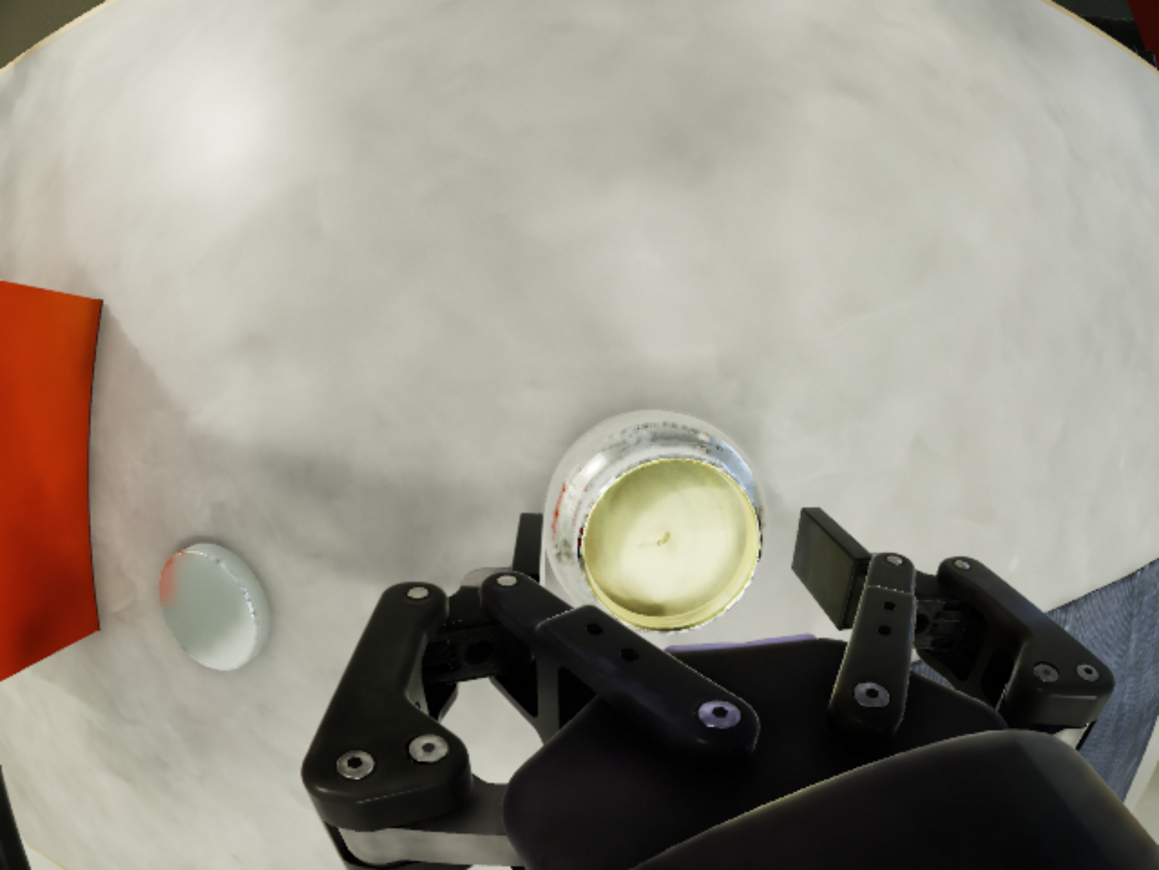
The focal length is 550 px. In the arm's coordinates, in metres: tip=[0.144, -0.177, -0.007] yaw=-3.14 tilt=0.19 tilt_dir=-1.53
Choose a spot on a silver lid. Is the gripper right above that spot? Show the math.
Silver lid: pixel (223, 595)
Going straight down, the gripper lands at: (668, 522)
Offset right in the image ≈ -0.193 m
Offset up in the image ≈ -0.049 m
Image right, in the arm's axes = (cos(yaw), sin(yaw)) = (cos(-3.14), sin(-3.14)) = (-1.000, -0.002)
Image up, in the arm's axes = (-sin(yaw), cos(yaw)) = (0.002, -1.000)
Move = offset right × image right + offset up × image up = -0.193 × (-1.000, -0.002) + (-0.049) × (0.002, -1.000) = (0.193, 0.049) m
New position = tip + move = (0.144, -0.177) + (0.193, 0.049) = (0.337, -0.128) m
Distance to move = √(0.193² + 0.049²) = 0.199 m
Lined up (within 0.02 m)? 0.199 ≥ 0.02, so no
